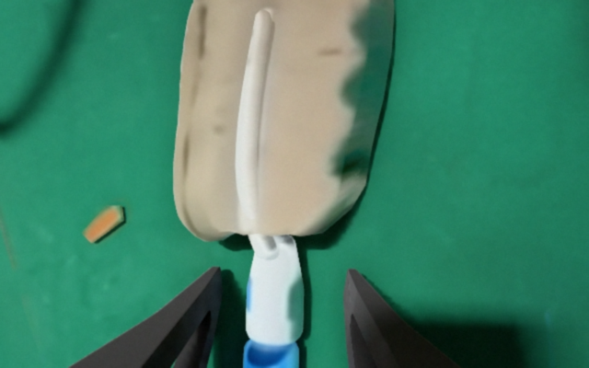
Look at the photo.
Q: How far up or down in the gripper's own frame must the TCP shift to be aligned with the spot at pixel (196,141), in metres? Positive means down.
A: -0.051
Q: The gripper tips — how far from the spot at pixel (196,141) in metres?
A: 0.058
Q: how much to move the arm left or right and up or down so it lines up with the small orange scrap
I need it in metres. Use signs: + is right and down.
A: (-0.065, -0.020)
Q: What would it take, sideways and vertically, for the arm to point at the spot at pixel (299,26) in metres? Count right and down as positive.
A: (0.005, -0.083)
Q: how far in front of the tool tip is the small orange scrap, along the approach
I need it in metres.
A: 0.011
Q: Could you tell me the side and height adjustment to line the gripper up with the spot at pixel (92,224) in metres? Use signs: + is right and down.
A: (-0.072, -0.017)
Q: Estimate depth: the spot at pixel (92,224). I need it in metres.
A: 0.114
